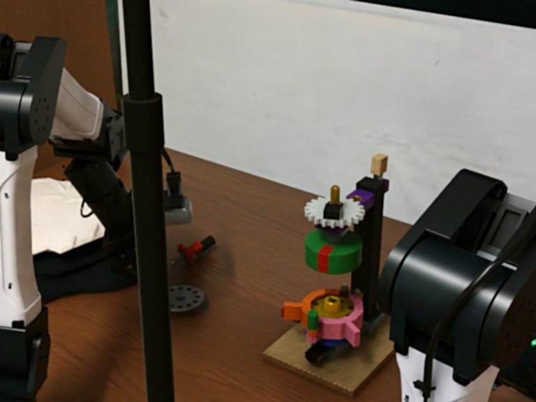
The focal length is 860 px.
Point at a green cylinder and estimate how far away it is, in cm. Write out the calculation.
Position in the image: (323, 259)
Edges: (305, 251), (361, 251)
Size in the image = 361 - 305 = 56 px
Physical size: about 7.0 cm
Distance = focal length * physical size / size in the image = 860 * 7.0 / 56 = 107.5 cm
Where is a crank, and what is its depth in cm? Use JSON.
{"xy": [202, 245], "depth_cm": 140.2}
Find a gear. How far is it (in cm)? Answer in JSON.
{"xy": [315, 212], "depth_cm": 105.8}
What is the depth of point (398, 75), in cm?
142.8
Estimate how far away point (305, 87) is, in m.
1.550
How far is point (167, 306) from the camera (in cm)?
72.4
